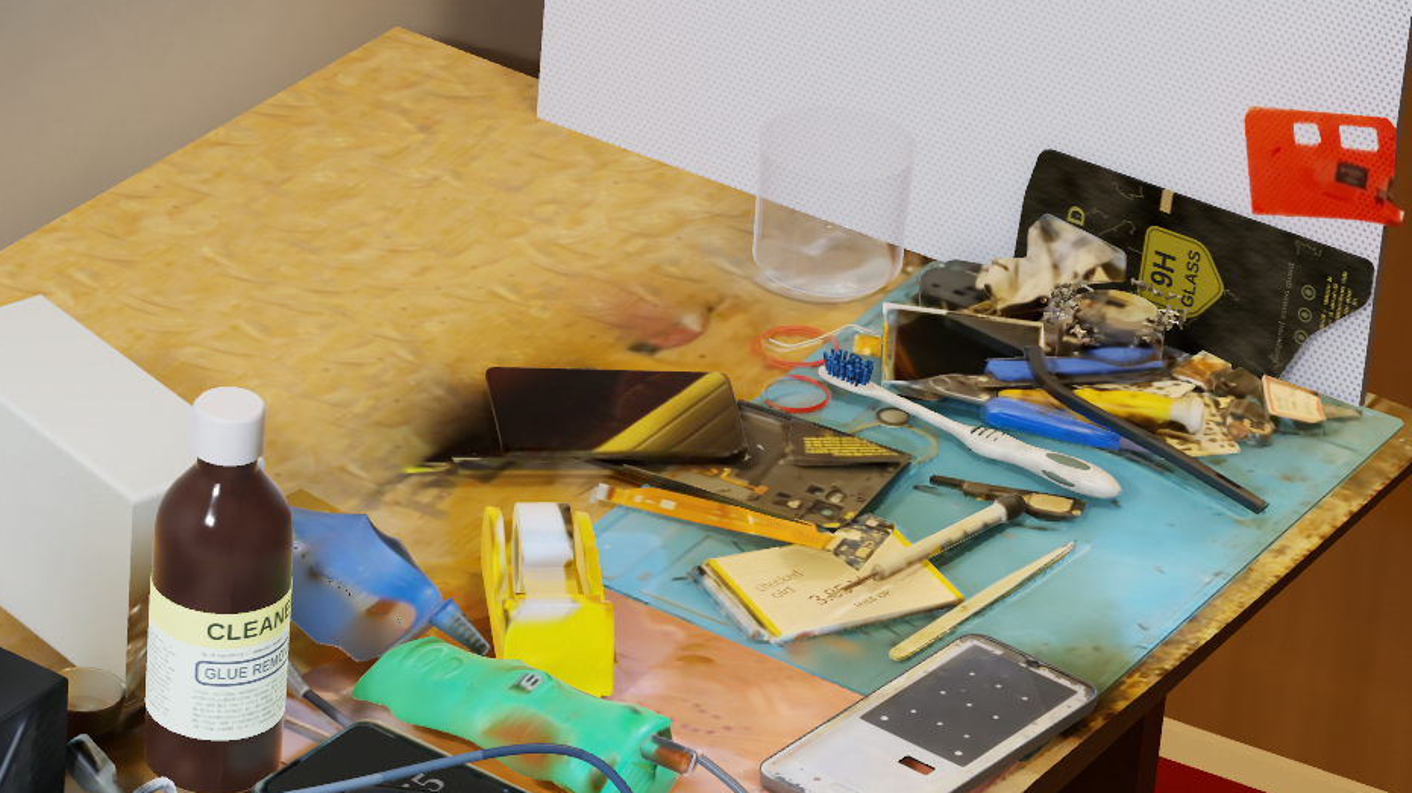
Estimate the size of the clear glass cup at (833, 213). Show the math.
Physical size ≈ 9.1 cm
Opposite edges: (829, 297), (839, 106)
Apparent size = √((839 − 829)² + (297 − 106)²) = 191 px
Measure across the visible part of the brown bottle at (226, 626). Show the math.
Physical size ≈ 5.6 cm
Opposite edges: (148, 623), (289, 630)
Apparent size = √((289 − 148)² + (630 − 623)²) = 141 px
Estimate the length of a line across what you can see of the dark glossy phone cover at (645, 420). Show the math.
Physical size ≈ 10.8 cm
Opposite edges: (494, 420), (741, 420)
Apparent size = 741 − 494 = 247 px
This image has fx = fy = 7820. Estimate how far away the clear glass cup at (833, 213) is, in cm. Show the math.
Distance = focal length × physical size ÷ apparent size = 7820 × 9.1 ÷ 191 = 372.6 cm
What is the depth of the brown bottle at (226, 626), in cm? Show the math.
Distance = focal length × physical size ÷ apparent size = 7820 × 5.6 ÷ 141 = 310.6 cm
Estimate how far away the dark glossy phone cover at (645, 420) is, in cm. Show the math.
Distance = focal length × physical size ÷ apparent size = 7820 × 10.8 ÷ 247 = 341.9 cm
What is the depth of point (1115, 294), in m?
3.475
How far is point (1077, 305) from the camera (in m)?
3.460
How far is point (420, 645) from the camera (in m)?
3.178
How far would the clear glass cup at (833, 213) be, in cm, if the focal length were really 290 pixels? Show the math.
Distance = focal length × physical size ÷ apparent size = 290 × 9.1 ÷ 191 = 13.8 cm
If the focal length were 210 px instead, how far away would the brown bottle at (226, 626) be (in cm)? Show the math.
Distance = focal length × physical size ÷ apparent size = 210 × 5.6 ÷ 141 = 8.3 cm
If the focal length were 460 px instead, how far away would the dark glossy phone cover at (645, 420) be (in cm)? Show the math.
Distance = focal length × physical size ÷ apparent size = 460 × 10.8 ÷ 247 = 20.1 cm
